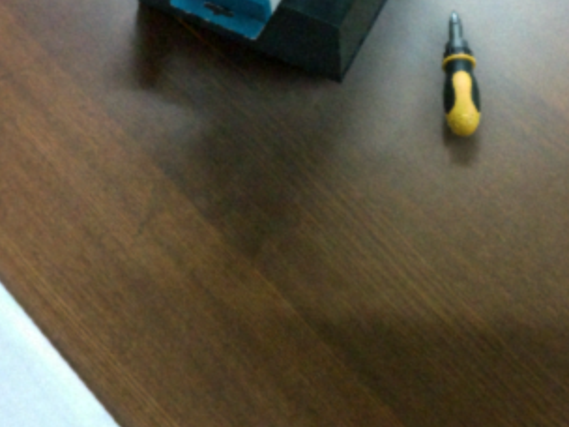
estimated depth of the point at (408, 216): 60.1 centimeters.
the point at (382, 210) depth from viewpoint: 60.5 centimeters.
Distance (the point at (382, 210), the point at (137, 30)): 27.2 centimeters.
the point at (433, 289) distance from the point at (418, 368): 6.1 centimeters.
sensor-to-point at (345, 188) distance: 61.4 centimeters.
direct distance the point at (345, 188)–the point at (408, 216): 5.6 centimeters.
